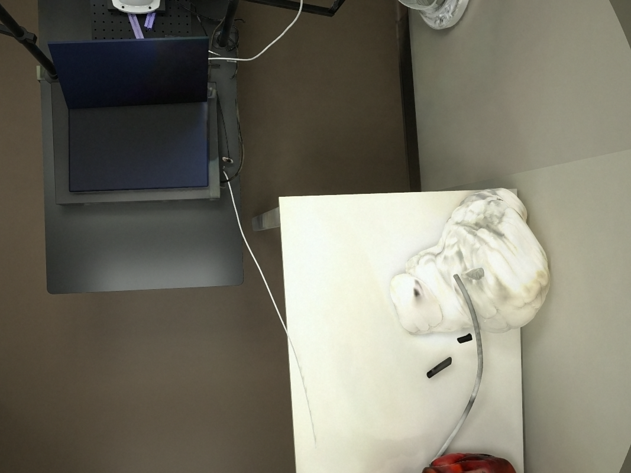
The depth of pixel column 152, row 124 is 5.5 feet.
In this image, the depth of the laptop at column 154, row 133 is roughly 5.5 feet.
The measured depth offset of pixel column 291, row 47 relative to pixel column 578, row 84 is 3.5 feet.
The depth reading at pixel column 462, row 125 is 7.3 feet.
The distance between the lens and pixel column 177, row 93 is 5.4 feet.
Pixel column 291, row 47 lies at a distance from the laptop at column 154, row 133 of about 4.0 feet.
